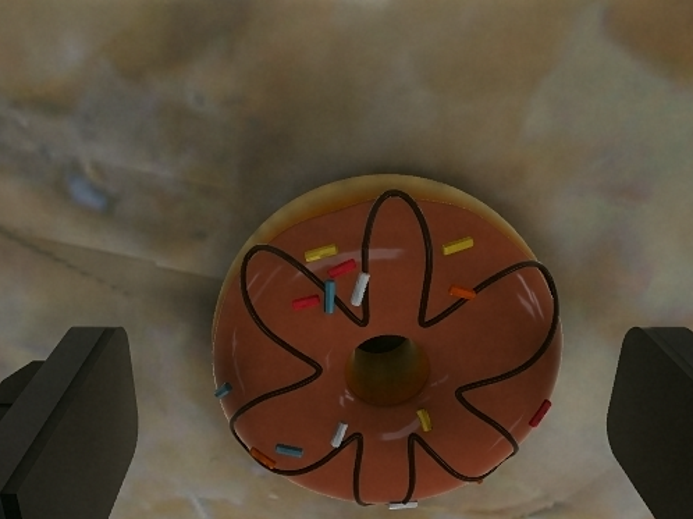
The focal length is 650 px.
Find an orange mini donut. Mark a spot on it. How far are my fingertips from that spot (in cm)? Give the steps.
Where the fingertips would meet: at (372, 373), depth: about 10.2 cm
Orange mini donut: at (439, 411), depth: about 9.9 cm
Ahead = object depth - fingertip depth = 9.9 - 10.2 = -0.3 cm
Right of the fingertips: about 1.0 cm
Down from the fingertips: about 0.5 cm
Distance = sqrt(ahead^2 + right^2 + down^2) = sqrt((-0.3)^2 + 1.0^2 + 0.5^2) = 1.2 cm
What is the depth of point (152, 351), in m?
0.121
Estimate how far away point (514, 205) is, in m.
0.109
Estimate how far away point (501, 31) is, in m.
0.098
